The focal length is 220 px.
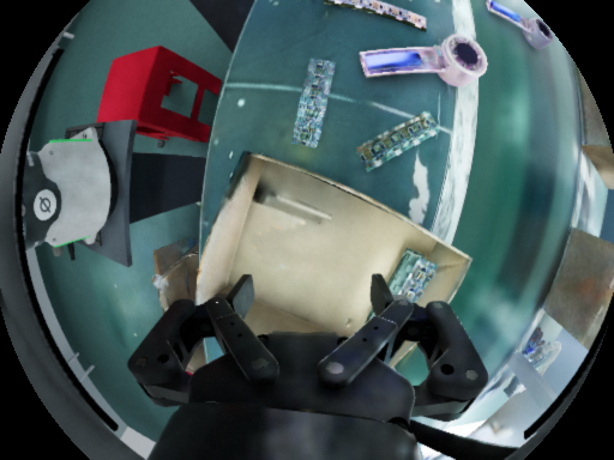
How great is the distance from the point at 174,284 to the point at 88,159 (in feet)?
1.956

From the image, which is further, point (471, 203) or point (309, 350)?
point (471, 203)

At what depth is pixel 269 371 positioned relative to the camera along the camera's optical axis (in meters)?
0.061

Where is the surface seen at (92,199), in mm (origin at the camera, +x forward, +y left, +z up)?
(188, 284, 41)

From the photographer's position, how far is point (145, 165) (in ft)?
1.070

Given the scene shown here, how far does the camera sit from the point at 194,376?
2.38 inches

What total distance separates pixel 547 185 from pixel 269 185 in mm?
501

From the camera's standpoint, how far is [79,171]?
16.1 centimetres

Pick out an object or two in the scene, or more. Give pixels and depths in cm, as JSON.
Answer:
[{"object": "pink fan housing", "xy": [455, 70], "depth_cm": 16.0}, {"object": "circuit board strip", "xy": [421, 20], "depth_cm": 17.3}]

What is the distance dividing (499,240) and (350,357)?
13.94 inches

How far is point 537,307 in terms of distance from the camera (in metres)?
0.291

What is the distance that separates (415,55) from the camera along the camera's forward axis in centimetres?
16.9

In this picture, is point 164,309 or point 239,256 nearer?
point 239,256

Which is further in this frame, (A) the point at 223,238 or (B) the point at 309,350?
(A) the point at 223,238

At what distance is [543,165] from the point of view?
8.47 inches

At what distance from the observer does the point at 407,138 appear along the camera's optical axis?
222mm

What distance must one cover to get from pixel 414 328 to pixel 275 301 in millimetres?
218

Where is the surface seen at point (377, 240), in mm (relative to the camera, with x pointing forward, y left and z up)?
(256, -86, -12)
